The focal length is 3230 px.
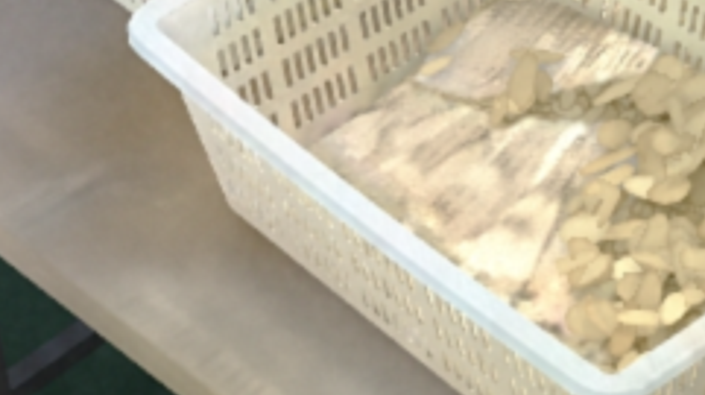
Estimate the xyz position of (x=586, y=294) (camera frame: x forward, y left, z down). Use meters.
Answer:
(2.456, -0.178, 0.073)

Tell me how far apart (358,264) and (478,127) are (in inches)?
9.16

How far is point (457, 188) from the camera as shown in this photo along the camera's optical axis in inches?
100.30

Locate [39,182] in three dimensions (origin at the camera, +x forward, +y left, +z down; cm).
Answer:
(262.1, 25.4, -1.2)

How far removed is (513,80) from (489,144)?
0.060m

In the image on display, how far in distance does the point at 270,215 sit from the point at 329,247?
75 mm

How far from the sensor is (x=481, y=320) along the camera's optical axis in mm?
2208

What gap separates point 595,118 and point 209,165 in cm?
32.0

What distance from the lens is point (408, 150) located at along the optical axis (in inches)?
101.75

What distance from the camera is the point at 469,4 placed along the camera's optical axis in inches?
104.87

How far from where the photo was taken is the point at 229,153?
8.117ft

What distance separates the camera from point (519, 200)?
252.5 centimetres

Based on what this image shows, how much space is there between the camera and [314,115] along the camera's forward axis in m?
2.595

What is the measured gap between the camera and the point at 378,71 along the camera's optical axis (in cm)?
262.4

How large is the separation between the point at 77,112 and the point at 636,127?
0.477 metres

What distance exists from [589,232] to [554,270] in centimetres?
4.0

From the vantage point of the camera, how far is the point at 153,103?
2.679 metres

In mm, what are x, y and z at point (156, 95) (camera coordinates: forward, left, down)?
(2687, 163, -85)
